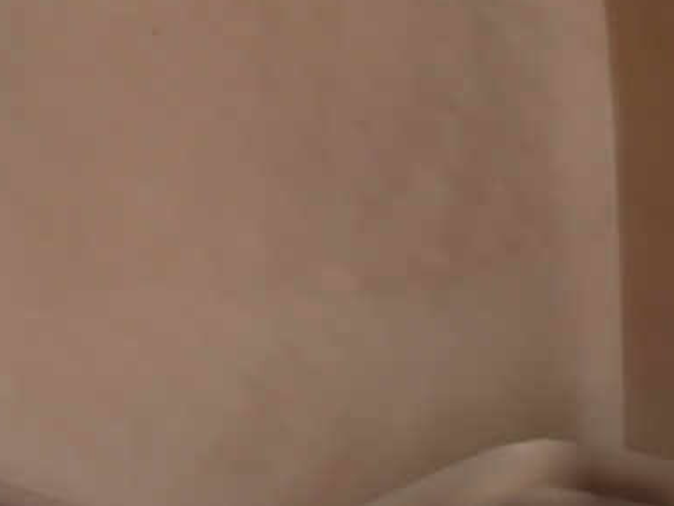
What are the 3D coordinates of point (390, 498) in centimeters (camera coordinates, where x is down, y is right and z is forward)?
(1.3, 0.3, 16.7)

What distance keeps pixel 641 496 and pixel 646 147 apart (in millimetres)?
100

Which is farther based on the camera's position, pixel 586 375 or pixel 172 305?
pixel 586 375

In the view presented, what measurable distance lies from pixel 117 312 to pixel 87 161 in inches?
0.52

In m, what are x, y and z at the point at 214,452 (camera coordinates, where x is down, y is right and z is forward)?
(0.013, -0.008, 0.209)

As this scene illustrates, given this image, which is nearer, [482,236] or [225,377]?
[225,377]

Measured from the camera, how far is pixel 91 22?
22.9 cm

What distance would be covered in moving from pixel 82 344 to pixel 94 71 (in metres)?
0.03

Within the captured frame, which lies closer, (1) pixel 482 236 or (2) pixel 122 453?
(2) pixel 122 453

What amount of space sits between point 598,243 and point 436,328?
0.02m

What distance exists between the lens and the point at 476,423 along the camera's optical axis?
8.92 inches

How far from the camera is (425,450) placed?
0.22 metres

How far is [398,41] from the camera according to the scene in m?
0.24

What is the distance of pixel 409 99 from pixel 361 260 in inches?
0.75

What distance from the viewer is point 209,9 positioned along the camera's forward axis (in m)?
0.24

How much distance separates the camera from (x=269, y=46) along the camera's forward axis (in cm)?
23.7

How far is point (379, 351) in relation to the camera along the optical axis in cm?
22.4

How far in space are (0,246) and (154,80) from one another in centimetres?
2.3

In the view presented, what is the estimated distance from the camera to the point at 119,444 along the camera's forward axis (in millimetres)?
206

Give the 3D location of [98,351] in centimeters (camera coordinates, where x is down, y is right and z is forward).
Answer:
(0.7, -1.6, 21.0)

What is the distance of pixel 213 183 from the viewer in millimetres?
225
